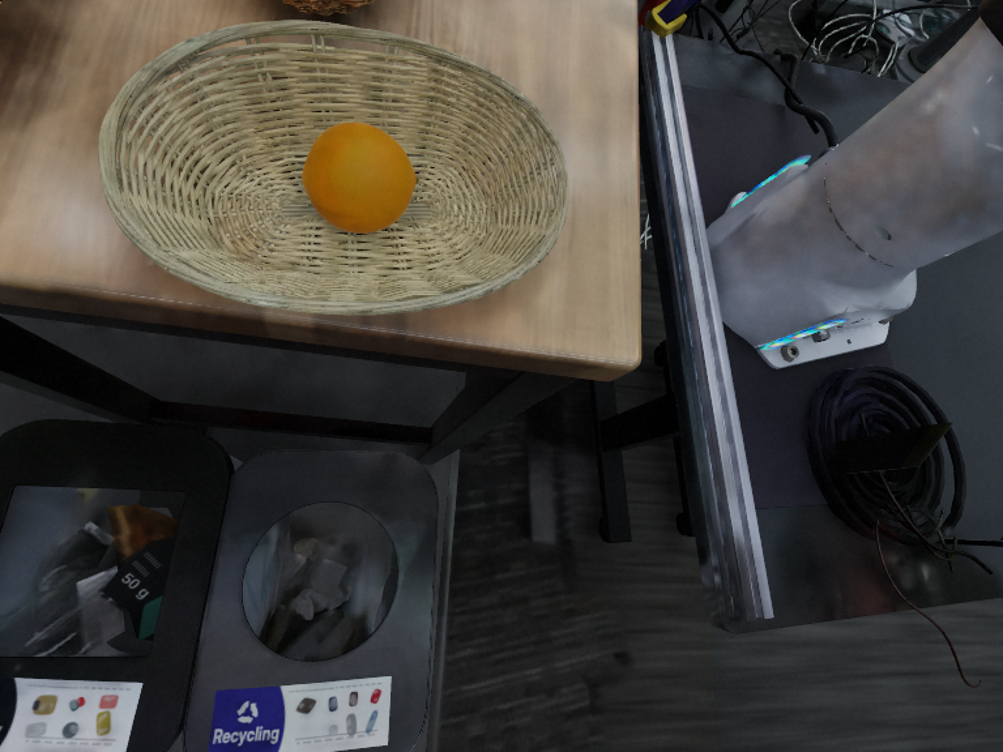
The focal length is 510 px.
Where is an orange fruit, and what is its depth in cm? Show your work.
Position in the image: (370, 197)
Endpoints: (334, 227), (382, 130)
Span in pixels = √((382 - 334)² + (227 - 130)²) = 108 px
Real span ≈ 5.7 cm
Depth = focal length × real span / span in pixels = 510 × 5.7 / 108 = 26.9 cm
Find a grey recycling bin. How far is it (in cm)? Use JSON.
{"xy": [312, 654], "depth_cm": 87.6}
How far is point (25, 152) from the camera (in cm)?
27.9
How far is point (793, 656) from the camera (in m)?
1.40
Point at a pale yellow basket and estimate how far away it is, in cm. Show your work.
Position in the image: (187, 256)
Endpoints: (99, 136), (567, 203)
Span in pixels = √((567 - 99)² + (203 - 136)²) = 473 px
Real span ≈ 23.4 cm
Depth = focal length × real span / span in pixels = 510 × 23.4 / 473 = 25.2 cm
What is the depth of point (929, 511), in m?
0.46
